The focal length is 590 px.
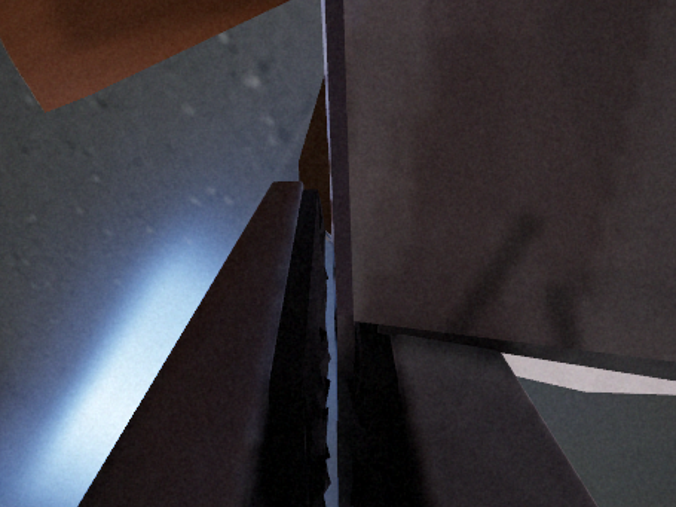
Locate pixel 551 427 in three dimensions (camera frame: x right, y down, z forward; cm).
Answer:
(21.4, 17.2, 59.3)

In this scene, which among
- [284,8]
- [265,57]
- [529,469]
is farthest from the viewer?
[265,57]

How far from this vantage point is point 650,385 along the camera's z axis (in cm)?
9.1

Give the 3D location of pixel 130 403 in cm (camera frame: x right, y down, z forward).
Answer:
(-32.3, 23.1, 93.0)

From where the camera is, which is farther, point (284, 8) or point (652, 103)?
point (284, 8)

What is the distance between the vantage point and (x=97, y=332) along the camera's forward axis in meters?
0.77

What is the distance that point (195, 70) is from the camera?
1.300 feet

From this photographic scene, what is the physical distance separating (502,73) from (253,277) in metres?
0.03

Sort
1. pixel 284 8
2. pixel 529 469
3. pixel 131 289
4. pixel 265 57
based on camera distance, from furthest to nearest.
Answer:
pixel 131 289 → pixel 265 57 → pixel 284 8 → pixel 529 469

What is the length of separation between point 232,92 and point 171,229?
0.19m

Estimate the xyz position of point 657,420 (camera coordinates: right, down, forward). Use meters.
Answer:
(0.285, 0.147, 0.528)

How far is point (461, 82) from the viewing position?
0.03 meters

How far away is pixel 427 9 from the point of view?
0.096ft

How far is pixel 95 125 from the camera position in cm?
47.1

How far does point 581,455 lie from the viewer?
61.5cm

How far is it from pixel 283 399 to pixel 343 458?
0.042 feet

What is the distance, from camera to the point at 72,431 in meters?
1.15

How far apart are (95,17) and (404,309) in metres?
0.14

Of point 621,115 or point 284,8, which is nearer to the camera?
point 621,115

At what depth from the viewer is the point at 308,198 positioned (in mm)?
70

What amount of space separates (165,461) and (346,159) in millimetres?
19

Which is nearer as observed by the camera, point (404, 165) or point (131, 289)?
point (404, 165)
